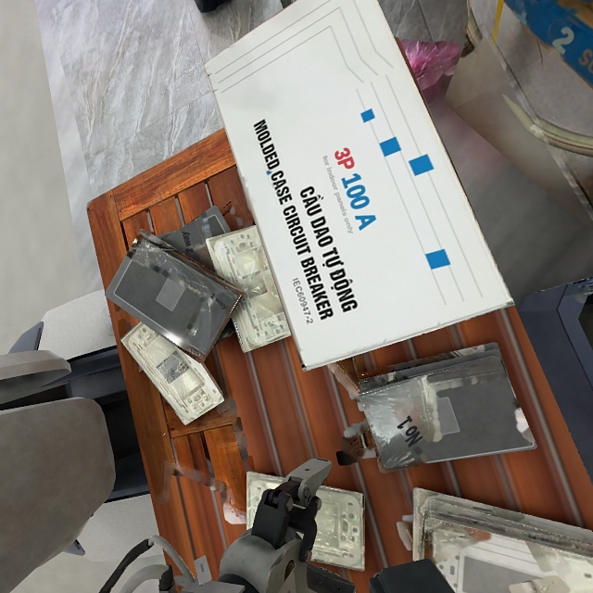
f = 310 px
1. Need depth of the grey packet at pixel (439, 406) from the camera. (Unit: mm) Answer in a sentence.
The scene depth at the grey packet at pixel (439, 406) is 267 mm.
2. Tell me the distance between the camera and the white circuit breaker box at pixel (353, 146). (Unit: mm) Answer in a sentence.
The distance from the camera to the white circuit breaker box at pixel (353, 146) comes out to 246 mm.
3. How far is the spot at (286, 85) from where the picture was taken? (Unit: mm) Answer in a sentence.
Looking through the camera, the spot at (286, 85) is about 265 mm away.
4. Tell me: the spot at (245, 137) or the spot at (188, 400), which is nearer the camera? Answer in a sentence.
Comparing how far the spot at (245, 137) and the spot at (188, 400) are from the camera, the nearer is the spot at (245, 137).
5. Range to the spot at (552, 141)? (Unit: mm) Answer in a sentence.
The estimated depth of the spot at (552, 141) from the camera is 564 mm.
